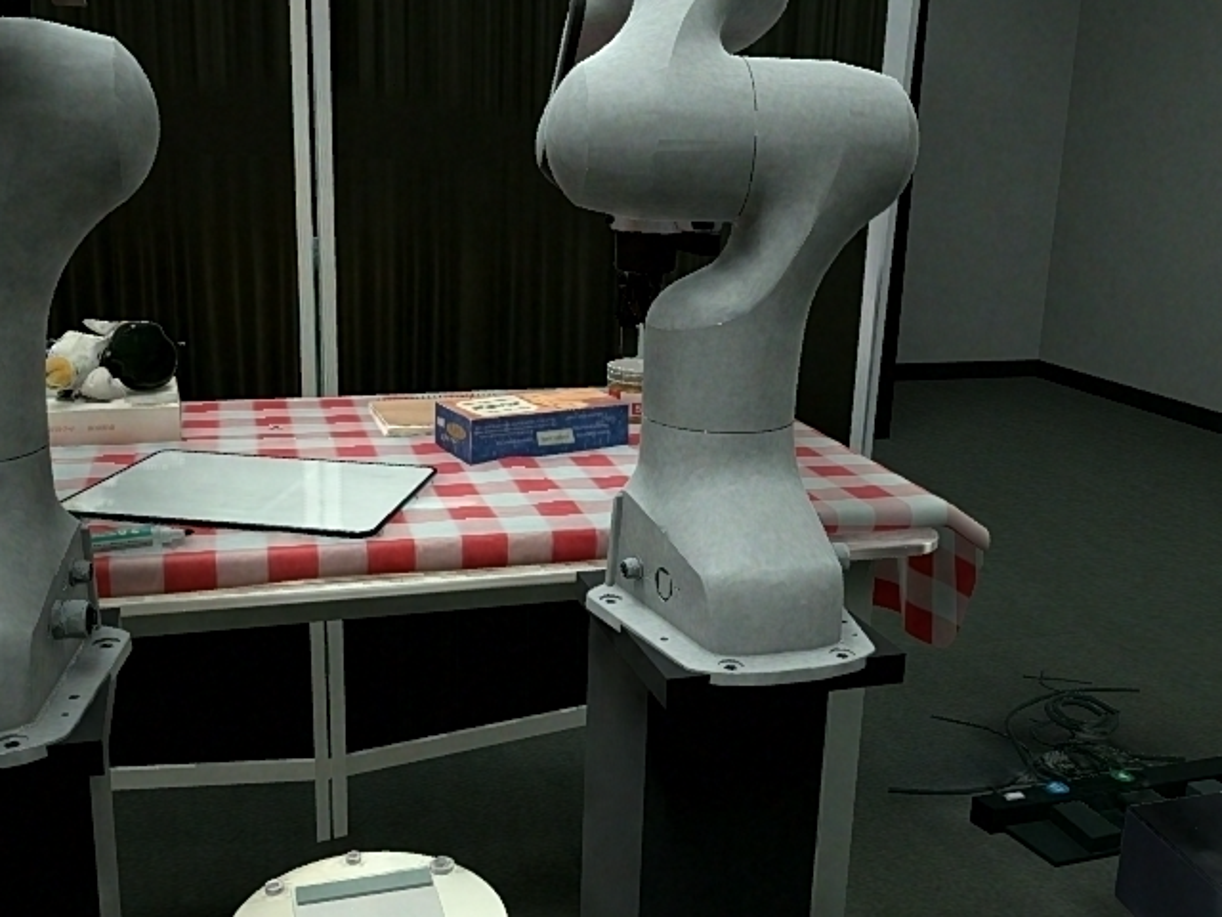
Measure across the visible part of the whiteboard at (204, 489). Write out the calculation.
Physical span ≈ 30.6 cm
Edges: (95, 482), (408, 503)
Apparent span = √((408 − 95)² + (503 − 482)²) = 314 px
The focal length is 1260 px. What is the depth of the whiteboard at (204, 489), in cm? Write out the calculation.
Distance from the camera = focal length × physical span / apparent span = 1260 × 30.6 / 314 = 122.8 cm
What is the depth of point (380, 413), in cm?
150.7
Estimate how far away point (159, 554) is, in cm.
104.0
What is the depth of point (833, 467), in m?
1.386
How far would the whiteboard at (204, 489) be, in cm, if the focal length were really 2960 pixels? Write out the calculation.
Distance from the camera = focal length × physical span / apparent span = 2960 × 30.6 / 314 = 288.5 cm
